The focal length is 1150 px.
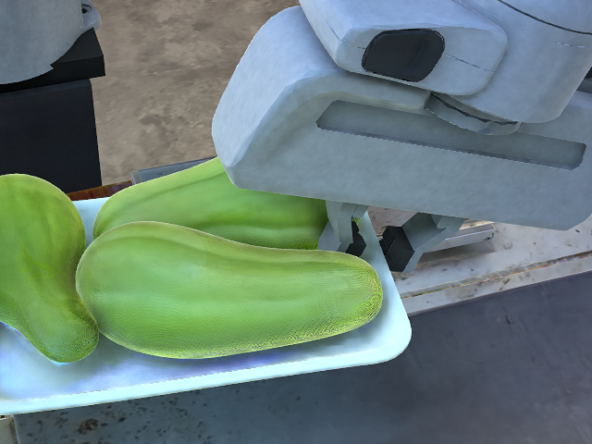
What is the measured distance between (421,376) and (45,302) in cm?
23.4

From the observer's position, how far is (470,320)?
0.676 metres

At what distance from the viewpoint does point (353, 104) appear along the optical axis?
1.594 feet

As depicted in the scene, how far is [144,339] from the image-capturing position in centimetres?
50.7

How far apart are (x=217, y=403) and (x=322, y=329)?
4.90 inches

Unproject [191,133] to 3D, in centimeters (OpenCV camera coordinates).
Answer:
(-20.7, -17.6, 228.6)

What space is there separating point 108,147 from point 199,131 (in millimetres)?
182

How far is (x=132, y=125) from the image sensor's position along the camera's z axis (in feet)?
7.502

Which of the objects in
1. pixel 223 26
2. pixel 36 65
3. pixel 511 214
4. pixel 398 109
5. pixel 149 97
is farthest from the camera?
pixel 223 26

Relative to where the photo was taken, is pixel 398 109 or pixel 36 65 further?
pixel 36 65

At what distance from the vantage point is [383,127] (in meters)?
0.499

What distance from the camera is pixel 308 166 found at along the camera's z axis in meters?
0.498

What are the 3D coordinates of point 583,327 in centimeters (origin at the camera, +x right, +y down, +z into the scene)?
(16.9, 6.2, 67.5)

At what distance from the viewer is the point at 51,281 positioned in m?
0.520

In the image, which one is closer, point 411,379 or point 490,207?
point 490,207

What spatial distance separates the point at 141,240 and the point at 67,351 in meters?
0.058

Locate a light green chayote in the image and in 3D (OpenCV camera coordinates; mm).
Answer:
(154, 274), at (-62, 23, 505)

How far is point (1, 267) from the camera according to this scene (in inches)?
20.55
